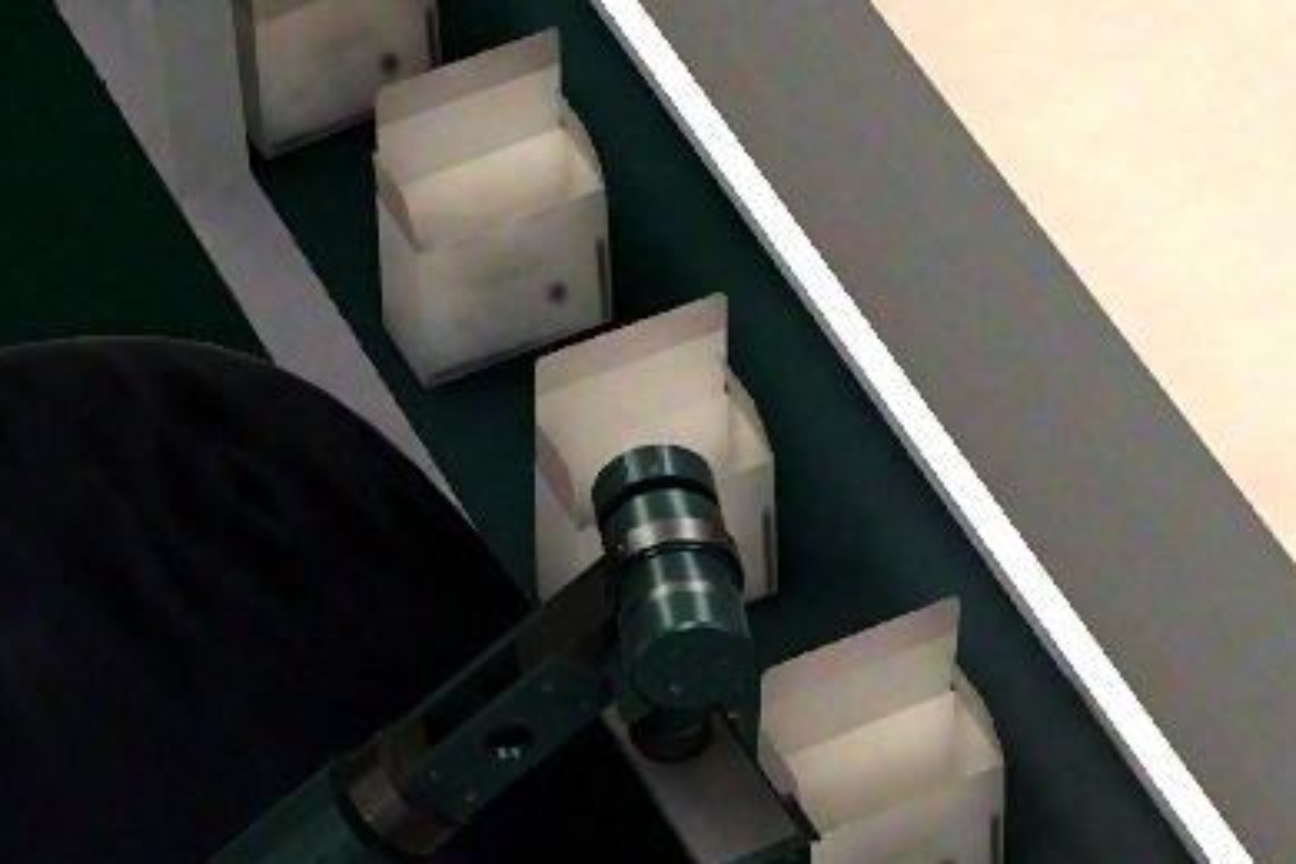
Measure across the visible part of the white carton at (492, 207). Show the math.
Actual size ≈ 11.4 cm
Opposite edges: (379, 243), (600, 173)
Size in pixels = √((600 - 379)² + (243 - 173)²) = 232 px
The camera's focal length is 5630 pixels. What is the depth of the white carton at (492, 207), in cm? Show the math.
Depth = focal length × actual size / size in pixels = 5630 × 11.4 / 232 = 276.6 cm
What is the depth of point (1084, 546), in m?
0.96
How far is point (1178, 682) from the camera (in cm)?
94.6
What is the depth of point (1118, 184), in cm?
216.3
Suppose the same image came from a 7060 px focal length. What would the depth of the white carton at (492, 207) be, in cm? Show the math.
Depth = focal length × actual size / size in pixels = 7060 × 11.4 / 232 = 346.9 cm
